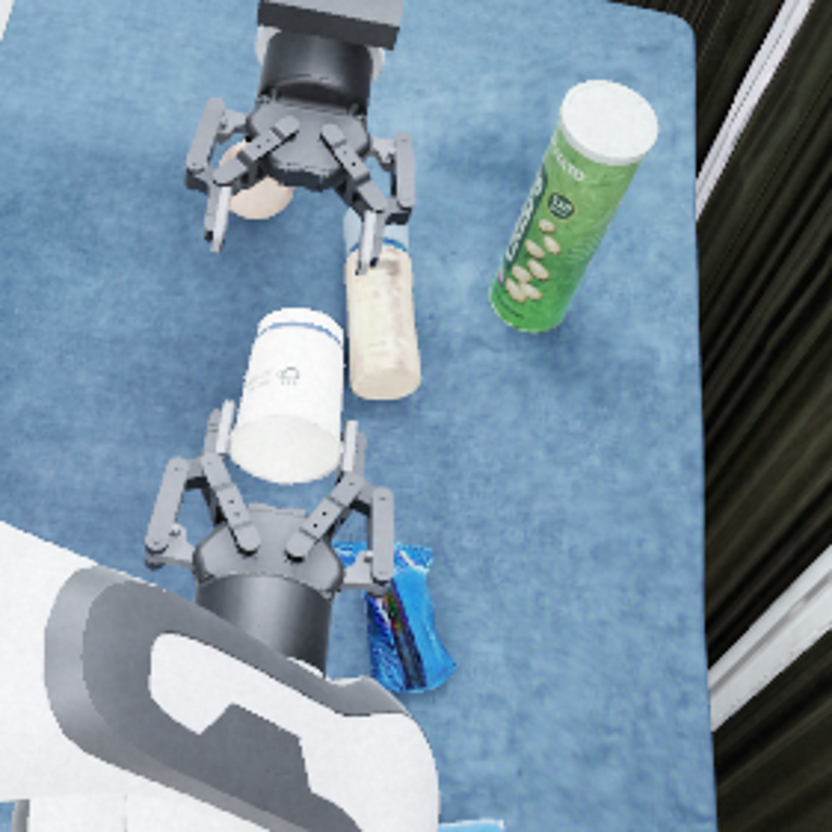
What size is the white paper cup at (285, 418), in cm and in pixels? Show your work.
Physical span ≈ 10.5 cm
Endpoints: (285, 308), (285, 481)
Span in the image = 481 - 308 = 173 px
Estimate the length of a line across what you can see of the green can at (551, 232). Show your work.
Physical span ≈ 6.5 cm
Endpoints: (518, 217), (595, 252)
Span in the image = sqrt((595 - 518)^2 + (252 - 217)^2) = 85 px
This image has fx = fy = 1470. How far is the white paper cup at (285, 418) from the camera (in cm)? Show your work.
Depth = focal length * physical span / span in the image = 1470 * 10.5 / 173 = 89.2 cm
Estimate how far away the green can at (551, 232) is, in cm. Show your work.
Depth = focal length * physical span / span in the image = 1470 * 6.5 / 85 = 112.4 cm
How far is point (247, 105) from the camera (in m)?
1.275
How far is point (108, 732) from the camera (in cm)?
45.8
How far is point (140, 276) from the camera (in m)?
1.156
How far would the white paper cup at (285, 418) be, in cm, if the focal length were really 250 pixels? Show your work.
Depth = focal length * physical span / span in the image = 250 * 10.5 / 173 = 15.2 cm
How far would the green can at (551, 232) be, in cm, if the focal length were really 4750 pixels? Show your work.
Depth = focal length * physical span / span in the image = 4750 * 6.5 / 85 = 363.2 cm
